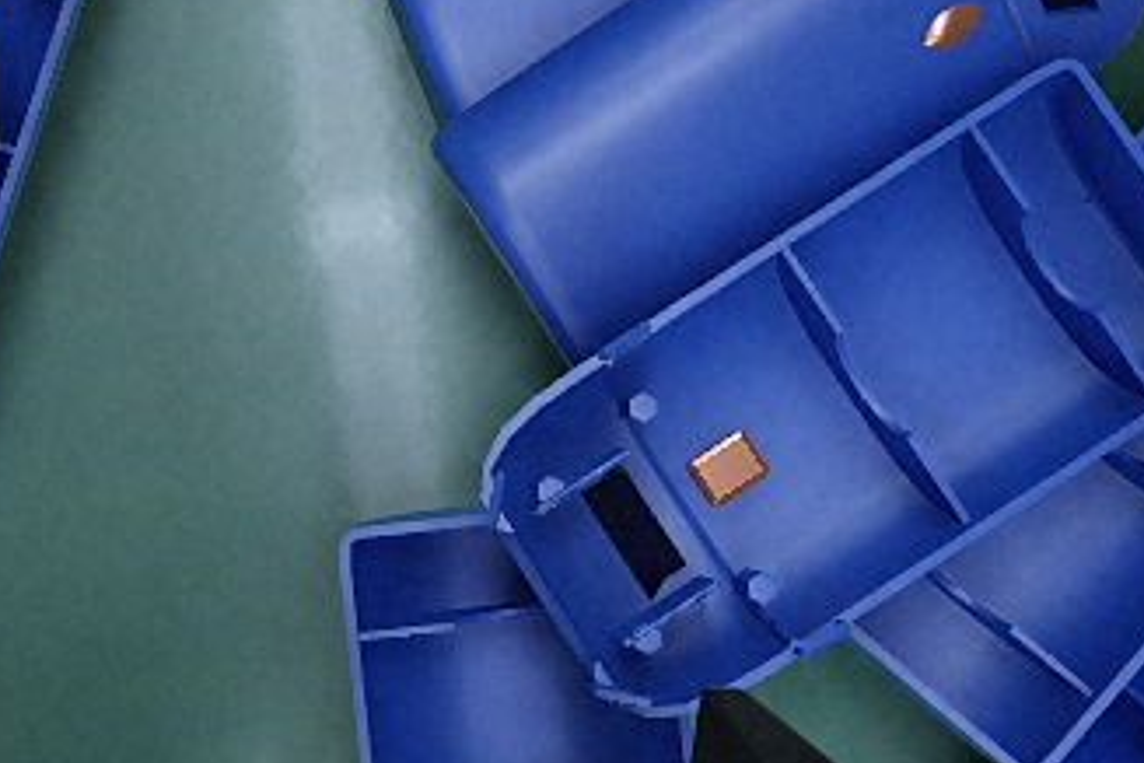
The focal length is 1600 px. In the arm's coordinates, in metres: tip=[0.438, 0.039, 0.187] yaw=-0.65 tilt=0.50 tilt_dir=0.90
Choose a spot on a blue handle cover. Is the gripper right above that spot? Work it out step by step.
Blue handle cover: at (750, 432)
Where the gripper would land: (321, 566)
Gap right in the picture ≈ 0.055 m
Gap up in the picture ≈ 0.020 m
Picture right, in the arm's axes = (cos(yaw), sin(yaw)) = (cos(-0.65), sin(-0.65)) = (0.796, -0.605)
Picture up, in the arm's axes = (-sin(yaw), cos(yaw)) = (0.605, 0.796)
Move = gap right · picture right + gap up · picture up = 0.055 · (0.796, -0.605) + 0.020 · (0.605, 0.796) = (0.056, -0.017) m
Goal = tip + move = (0.438, 0.039) + (0.056, -0.017) = (0.494, 0.022) m
Length of the move = √(0.056² + (-0.017)²) = 0.059 m
Lined up (within 0.02 m)? 0.059 ≥ 0.02, so no
